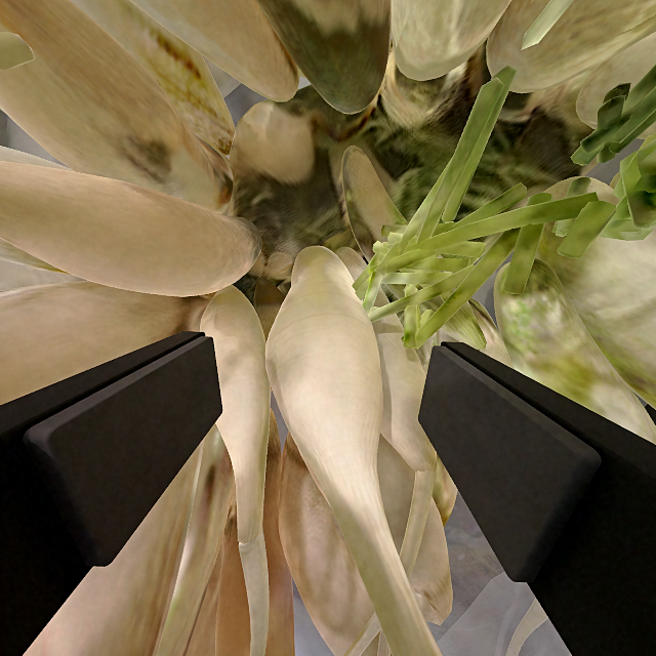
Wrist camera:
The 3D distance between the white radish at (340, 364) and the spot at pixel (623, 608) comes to 0.060 m.
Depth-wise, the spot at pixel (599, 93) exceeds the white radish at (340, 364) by 0.024 m.
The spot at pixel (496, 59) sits 0.103 m from the camera.
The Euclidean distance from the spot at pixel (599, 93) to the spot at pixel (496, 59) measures 0.051 m.
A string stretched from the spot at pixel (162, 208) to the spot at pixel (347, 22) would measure 0.109 m.
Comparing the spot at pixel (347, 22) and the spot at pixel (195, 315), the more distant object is the spot at pixel (195, 315).
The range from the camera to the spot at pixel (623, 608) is 0.022 m.
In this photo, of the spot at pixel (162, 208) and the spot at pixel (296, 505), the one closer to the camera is the spot at pixel (162, 208).
